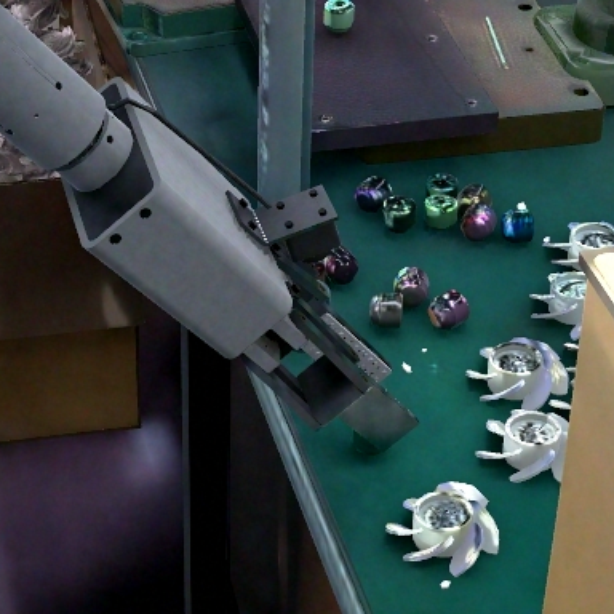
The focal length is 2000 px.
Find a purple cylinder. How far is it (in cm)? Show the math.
Position in the image: (453, 315)
Edge pixels: (430, 319), (466, 301)
Size in pixels = √((466 − 430)² + (319 − 301)²) = 40 px
True size ≈ 2.2 cm
Distance from the camera = focal length × true size / size in pixels = 2000 × 2.2 / 40 = 110.0 cm
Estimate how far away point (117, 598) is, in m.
1.953
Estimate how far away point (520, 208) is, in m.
1.173
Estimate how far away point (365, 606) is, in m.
0.904
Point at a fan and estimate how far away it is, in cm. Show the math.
Position in the image: (538, 370)
Edge pixels: (490, 389), (556, 353)
Size in pixels = √((556 − 490)² + (389 − 353)²) = 75 px
True size ≈ 4.0 cm
Distance from the camera = focal length × true size / size in pixels = 2000 × 4.0 / 75 = 106.7 cm
